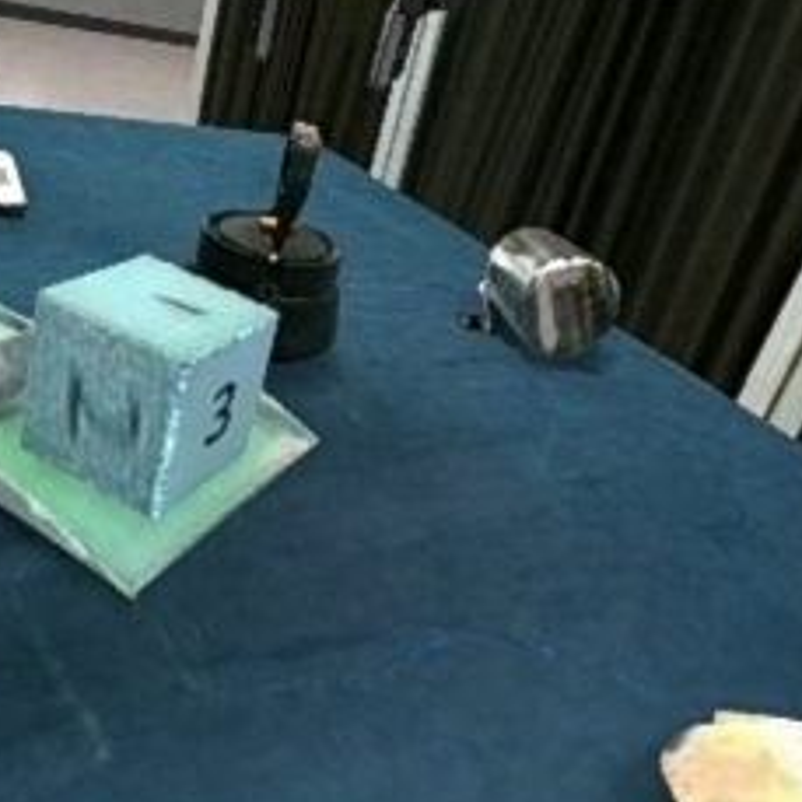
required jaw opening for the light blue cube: 0.100 m
